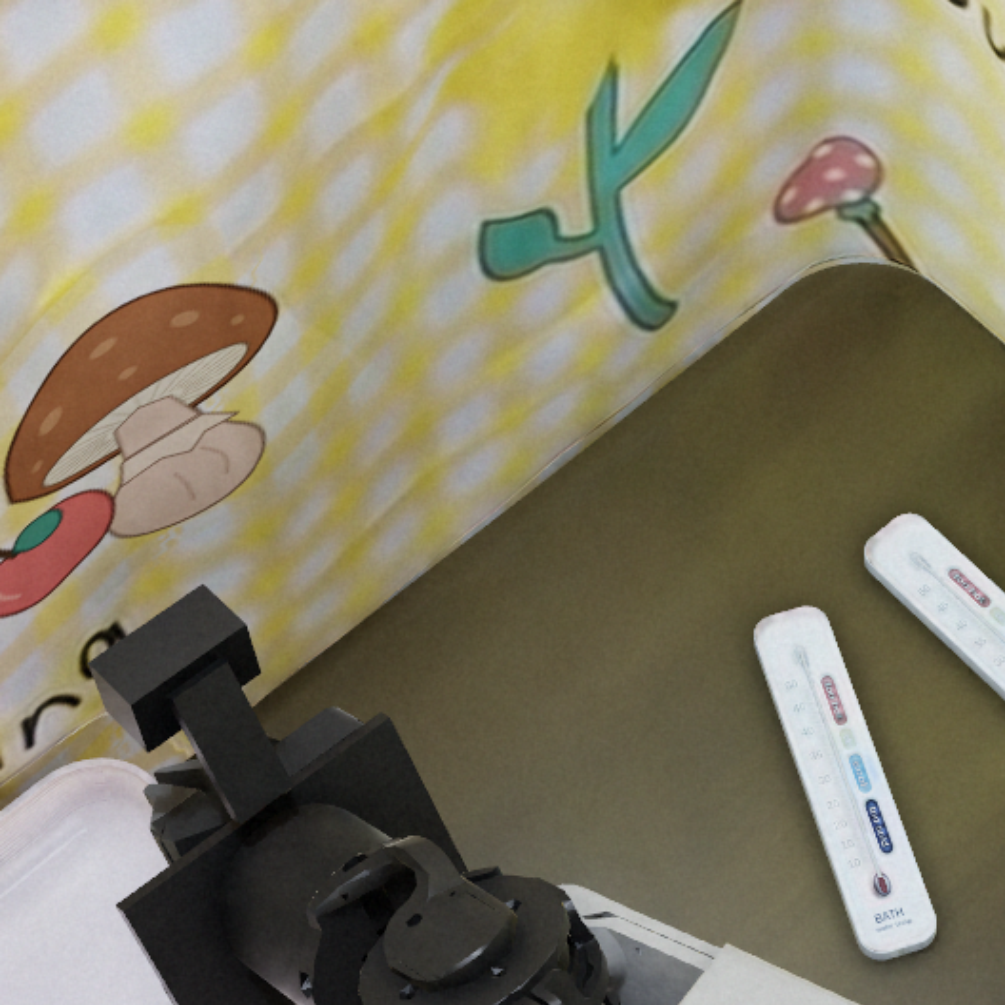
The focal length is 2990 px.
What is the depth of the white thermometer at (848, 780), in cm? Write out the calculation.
Physical span ≈ 3.0 cm
Edge pixels: (807, 795), (882, 769)
Apparent span = √((882 - 807)² + (795 - 769)²) = 79 px
Distance from the camera = focal length × physical span / apparent span = 2990 × 3.0 / 79 = 113.5 cm
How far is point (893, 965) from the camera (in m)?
1.088
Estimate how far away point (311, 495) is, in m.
1.032
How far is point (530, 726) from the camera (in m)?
1.138
